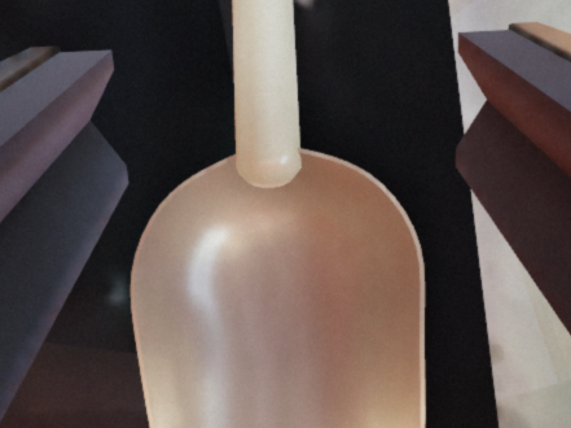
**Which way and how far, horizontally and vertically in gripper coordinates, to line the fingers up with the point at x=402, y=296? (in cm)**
right: 2.5 centimeters, then down: 5.2 centimeters

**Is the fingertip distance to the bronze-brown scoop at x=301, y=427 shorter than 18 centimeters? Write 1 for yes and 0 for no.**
1

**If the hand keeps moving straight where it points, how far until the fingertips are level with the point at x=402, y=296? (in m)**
0.041 meters

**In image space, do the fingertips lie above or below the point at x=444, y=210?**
above

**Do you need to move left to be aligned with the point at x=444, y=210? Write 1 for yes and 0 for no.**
0

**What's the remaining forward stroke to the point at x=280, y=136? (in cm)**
4.9 centimeters

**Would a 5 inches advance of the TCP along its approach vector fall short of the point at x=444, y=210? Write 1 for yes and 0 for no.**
0

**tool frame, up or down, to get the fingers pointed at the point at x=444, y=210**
down

